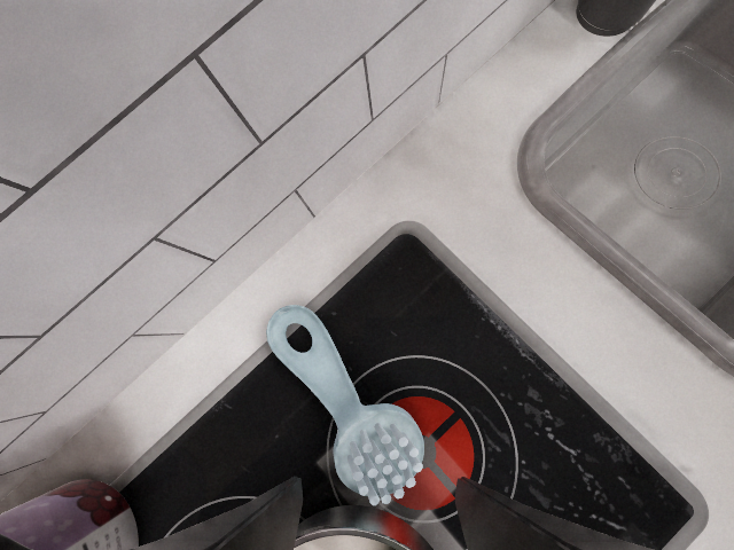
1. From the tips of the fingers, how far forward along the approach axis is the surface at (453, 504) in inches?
0.9 inches.
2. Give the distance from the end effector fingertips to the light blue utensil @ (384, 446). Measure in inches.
1.0 inches.
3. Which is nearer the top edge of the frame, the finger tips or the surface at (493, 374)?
The surface at (493, 374).
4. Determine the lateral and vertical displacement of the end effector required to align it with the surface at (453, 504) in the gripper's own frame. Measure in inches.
1.4 inches to the right, 1.6 inches down.
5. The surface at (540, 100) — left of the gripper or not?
No.
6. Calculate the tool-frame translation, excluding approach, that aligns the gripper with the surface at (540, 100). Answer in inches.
3.8 inches to the right, 5.7 inches up.
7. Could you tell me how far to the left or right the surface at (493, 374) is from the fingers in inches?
2.3 inches to the right.
